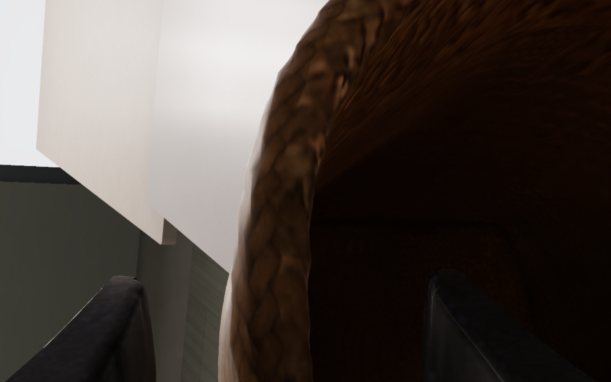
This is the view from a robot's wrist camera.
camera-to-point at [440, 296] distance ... 10.8 centimetres.
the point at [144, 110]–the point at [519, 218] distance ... 82.8 centimetres.
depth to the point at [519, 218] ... 39.4 centimetres.
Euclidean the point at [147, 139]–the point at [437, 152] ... 83.2 centimetres.
